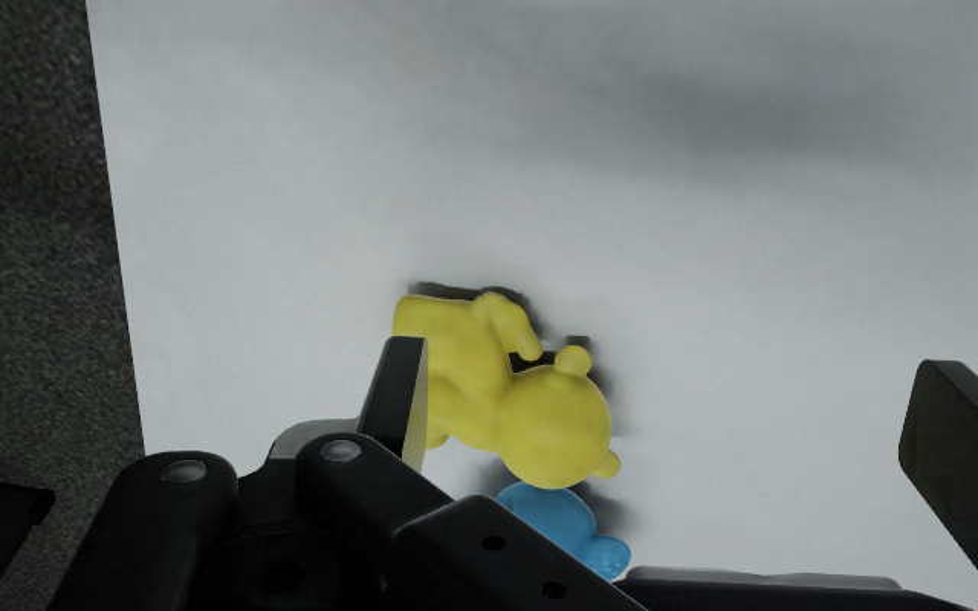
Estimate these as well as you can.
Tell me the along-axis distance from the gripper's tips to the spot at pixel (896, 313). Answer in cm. Approximately 13.6 centimetres.
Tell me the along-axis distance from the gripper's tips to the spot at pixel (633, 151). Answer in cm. Approximately 12.8 centimetres.
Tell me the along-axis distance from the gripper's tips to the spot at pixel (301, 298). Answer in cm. Approximately 15.6 centimetres.
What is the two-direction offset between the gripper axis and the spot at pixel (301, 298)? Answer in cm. 10.5 centimetres to the left, 5.0 centimetres down.
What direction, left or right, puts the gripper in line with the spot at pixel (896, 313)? Right.
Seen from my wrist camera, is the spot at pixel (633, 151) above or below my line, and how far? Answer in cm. 1.3 centimetres up.
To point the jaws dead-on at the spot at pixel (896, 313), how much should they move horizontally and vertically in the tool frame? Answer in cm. 10.8 centimetres to the right, 4.6 centimetres down.
